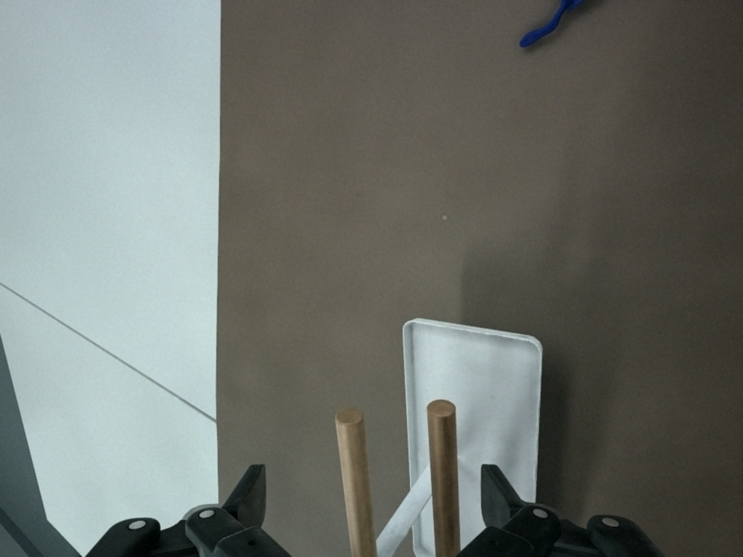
how far should the hand go to the side and up or down to be in front of the blue towel seen at x=553, y=22
=> right: 0.119 meters / up: 0.256 meters
How far left/right, up/down and in/out from the fingertips is point x=512, y=72?
=> right: 0.102 meters / up: 0.238 meters / forward: 0.132 meters
Relative to the gripper, is point x=453, y=234 on the left? (yes/no)
=> no
Sideways, where's point x=742, y=122 compared to the fingertips?
=> right: 0.221 meters
find the forward offset of the blue towel seen at x=553, y=22 from the fingertips along the tool axis
=> 0.099 meters
how far till the fingertips are even with point x=742, y=122
=> 0.073 meters
Along the gripper's axis, how far is point x=453, y=234 ahead of the jaws?
=> 0.190 meters
